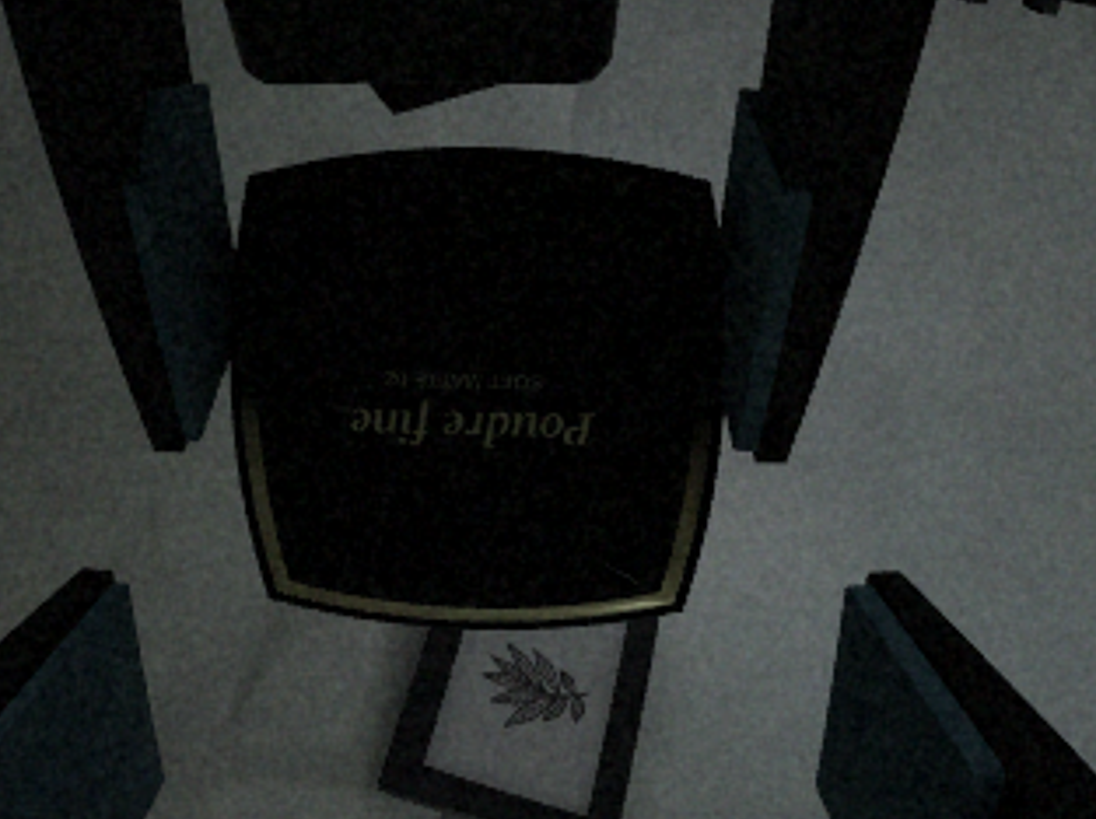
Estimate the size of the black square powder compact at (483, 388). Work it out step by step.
True size ≈ 6.8 cm
Opposite edges: (231, 388), (720, 388)
Apparent size = 720 - 231 = 489 px
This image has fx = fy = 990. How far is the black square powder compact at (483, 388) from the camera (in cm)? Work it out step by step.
Depth = focal length × true size / apparent size = 990 × 6.8 / 489 = 13.8 cm
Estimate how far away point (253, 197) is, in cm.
12.9
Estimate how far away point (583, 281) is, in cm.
12.7
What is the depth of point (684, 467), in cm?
13.6
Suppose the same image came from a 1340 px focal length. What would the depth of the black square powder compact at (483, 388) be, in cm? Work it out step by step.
Depth = focal length × true size / apparent size = 1340 × 6.8 / 489 = 18.6 cm
